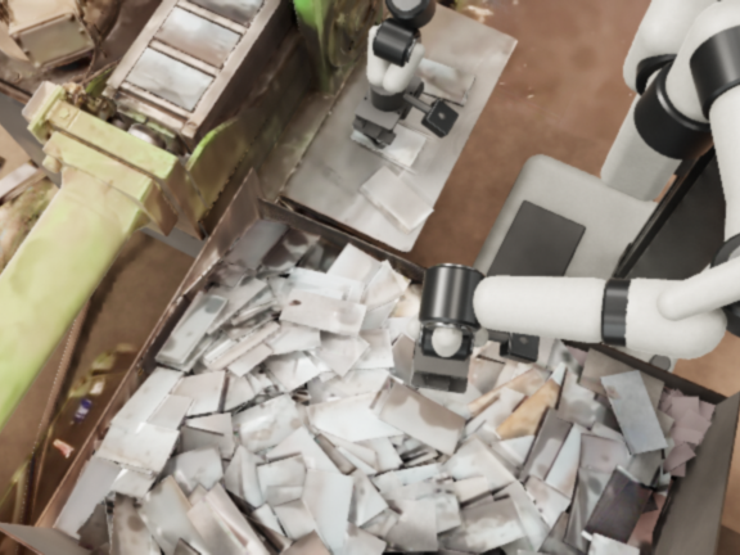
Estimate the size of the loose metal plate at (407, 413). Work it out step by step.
Physical size: about 11.5 cm
Edge pixels: (386, 399), (458, 438)
Apparent size = sqrt((458 - 386)^2 + (438 - 399)^2) = 82 px
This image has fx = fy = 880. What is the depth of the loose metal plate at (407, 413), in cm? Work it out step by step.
Depth = focal length * physical size / apparent size = 880 * 11.5 / 82 = 123.4 cm
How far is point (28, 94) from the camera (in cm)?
157.1
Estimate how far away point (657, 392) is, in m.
1.26
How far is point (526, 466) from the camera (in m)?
1.21
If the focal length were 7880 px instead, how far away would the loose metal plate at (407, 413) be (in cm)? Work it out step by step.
Depth = focal length * physical size / apparent size = 7880 * 11.5 / 82 = 1105.1 cm
